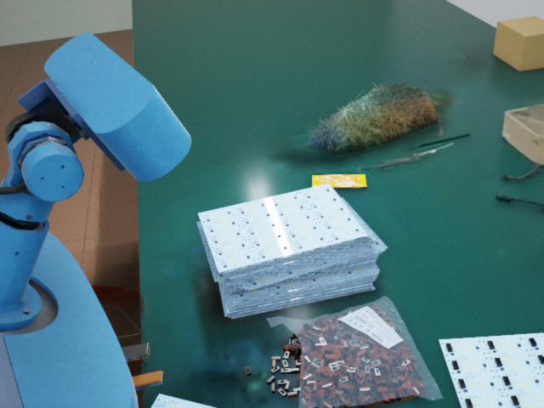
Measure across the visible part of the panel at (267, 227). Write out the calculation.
Actual span ≈ 23.9 cm
Endpoints: (208, 243), (347, 208)
Span in the image = √((347 - 208)² + (243 - 208)²) = 143 px
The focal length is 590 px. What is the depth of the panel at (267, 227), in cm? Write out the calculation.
Distance = focal length × actual span / span in the image = 590 × 23.9 / 143 = 98.6 cm
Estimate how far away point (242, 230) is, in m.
0.952
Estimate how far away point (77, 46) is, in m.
0.414
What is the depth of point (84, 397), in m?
0.351
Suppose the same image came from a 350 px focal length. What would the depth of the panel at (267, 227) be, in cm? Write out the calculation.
Distance = focal length × actual span / span in the image = 350 × 23.9 / 143 = 58.5 cm
